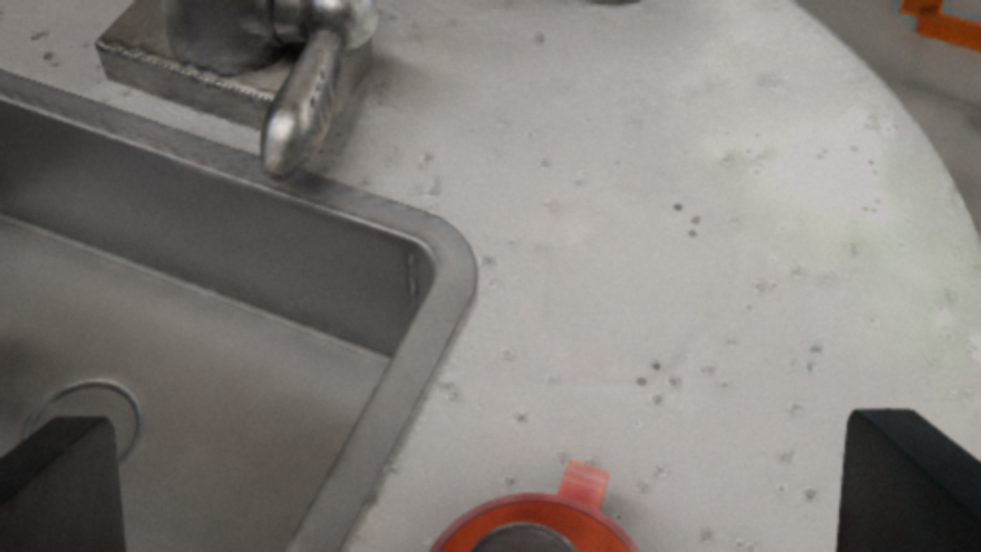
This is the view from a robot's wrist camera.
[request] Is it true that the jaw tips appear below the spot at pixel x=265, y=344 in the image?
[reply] yes
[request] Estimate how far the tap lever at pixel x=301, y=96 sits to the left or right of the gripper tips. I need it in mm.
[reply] left 60 mm
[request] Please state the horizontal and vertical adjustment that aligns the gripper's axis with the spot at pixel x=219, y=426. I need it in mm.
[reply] left 98 mm, then down 77 mm
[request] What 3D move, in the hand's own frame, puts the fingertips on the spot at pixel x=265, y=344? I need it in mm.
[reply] left 86 mm, then down 52 mm, then forward 264 mm
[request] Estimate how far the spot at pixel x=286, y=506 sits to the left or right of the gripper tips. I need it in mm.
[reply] left 70 mm
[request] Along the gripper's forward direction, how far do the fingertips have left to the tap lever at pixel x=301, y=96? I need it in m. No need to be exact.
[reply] approx. 0.22 m
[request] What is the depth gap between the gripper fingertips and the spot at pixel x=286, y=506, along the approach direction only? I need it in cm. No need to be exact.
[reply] approx. 21 cm
